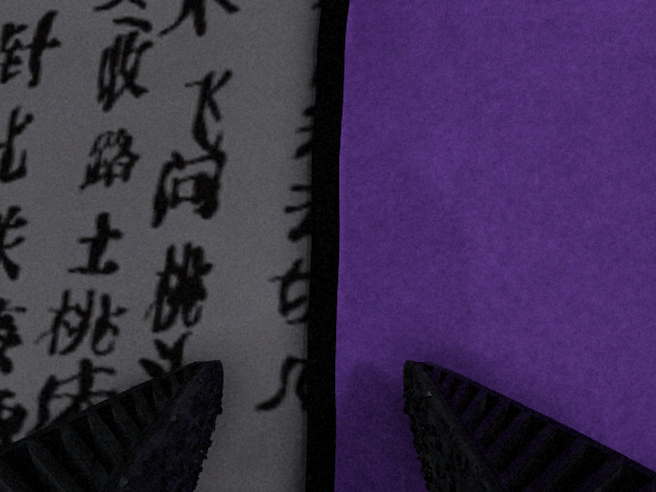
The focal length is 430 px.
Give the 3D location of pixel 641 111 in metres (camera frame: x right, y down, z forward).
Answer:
(0.069, -0.030, 0.095)

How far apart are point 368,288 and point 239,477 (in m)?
0.057

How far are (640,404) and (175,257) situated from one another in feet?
0.369

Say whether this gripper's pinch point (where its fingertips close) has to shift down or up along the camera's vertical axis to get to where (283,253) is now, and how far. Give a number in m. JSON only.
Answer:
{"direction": "up", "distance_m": 0.024}

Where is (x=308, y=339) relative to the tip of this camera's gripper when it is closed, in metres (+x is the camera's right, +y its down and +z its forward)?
(-0.002, -0.004, 0.015)

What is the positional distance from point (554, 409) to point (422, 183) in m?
0.058

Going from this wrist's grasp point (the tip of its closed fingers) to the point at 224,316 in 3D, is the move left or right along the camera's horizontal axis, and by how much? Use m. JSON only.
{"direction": "left", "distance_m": 0.023}

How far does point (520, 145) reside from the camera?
0.098 m

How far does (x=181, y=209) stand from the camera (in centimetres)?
11.2

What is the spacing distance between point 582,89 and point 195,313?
0.106 meters

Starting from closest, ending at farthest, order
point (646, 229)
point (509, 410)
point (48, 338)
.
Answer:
point (509, 410) → point (646, 229) → point (48, 338)

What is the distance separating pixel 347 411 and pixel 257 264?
0.041 m

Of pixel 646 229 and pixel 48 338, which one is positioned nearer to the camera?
pixel 646 229

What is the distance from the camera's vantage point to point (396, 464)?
3.86 inches

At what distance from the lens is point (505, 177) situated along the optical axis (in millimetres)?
98

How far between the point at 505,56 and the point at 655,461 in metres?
0.094

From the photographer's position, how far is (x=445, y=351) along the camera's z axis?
98 millimetres

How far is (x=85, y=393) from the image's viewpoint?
113 mm

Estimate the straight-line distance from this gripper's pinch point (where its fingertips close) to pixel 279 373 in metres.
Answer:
0.022

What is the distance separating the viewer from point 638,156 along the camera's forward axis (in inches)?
3.74

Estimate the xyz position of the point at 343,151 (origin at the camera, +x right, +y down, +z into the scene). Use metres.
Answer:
(0.004, -0.023, 0.103)

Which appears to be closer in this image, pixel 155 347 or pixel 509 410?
pixel 509 410

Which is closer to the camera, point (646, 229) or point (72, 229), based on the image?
point (646, 229)

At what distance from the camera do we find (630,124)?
0.096 m

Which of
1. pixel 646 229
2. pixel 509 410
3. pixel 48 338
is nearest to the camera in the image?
pixel 509 410

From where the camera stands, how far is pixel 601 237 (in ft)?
0.312

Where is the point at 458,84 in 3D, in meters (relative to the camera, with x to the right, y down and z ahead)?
(0.031, -0.038, 0.101)
